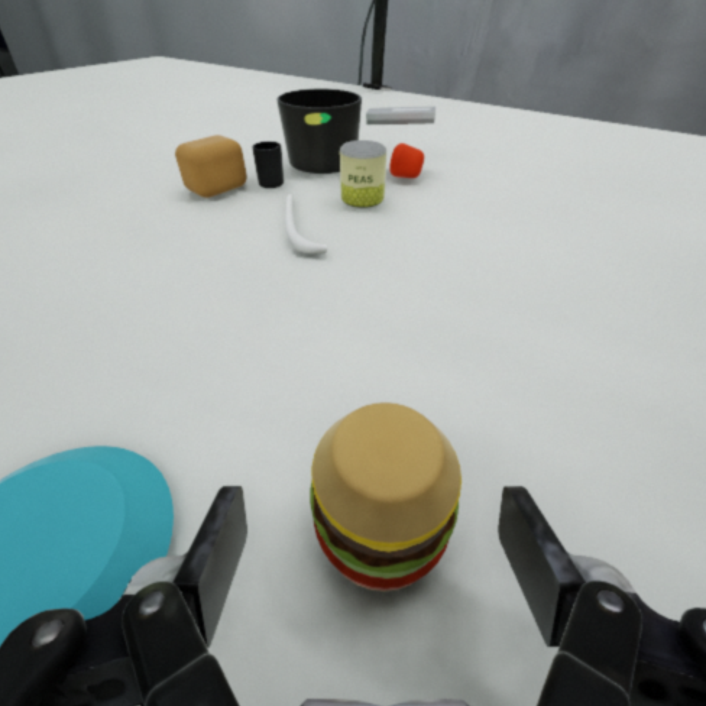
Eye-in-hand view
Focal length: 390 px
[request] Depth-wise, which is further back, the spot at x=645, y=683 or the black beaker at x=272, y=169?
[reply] the black beaker at x=272, y=169
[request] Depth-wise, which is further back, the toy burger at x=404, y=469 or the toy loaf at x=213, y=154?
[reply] the toy loaf
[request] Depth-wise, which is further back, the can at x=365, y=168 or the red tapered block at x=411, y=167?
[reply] the red tapered block
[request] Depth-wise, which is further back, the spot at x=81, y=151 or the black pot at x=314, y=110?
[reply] the spot at x=81, y=151
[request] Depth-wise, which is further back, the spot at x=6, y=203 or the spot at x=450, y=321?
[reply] the spot at x=6, y=203
